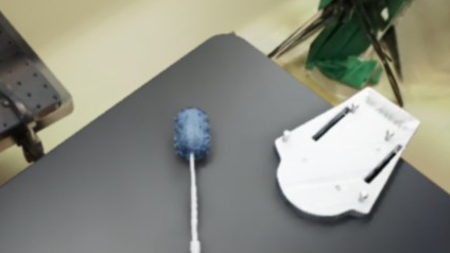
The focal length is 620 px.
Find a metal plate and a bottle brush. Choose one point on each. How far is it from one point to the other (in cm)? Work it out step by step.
Metal plate: pixel (365, 136), depth ≈ 103.7 cm
Bottle brush: pixel (189, 133), depth ≈ 98.6 cm
Difference across the image ≈ 29.3 cm
Depth difference = 103.7 - 98.6 = 5.1 cm
Distance = sqrt(difference across the image^2 + depth difference^2) = sqrt(29.3^2 + 5.1^2) = 29.7 cm
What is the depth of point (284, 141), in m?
1.017
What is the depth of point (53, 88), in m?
1.027
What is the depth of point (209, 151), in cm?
102.8
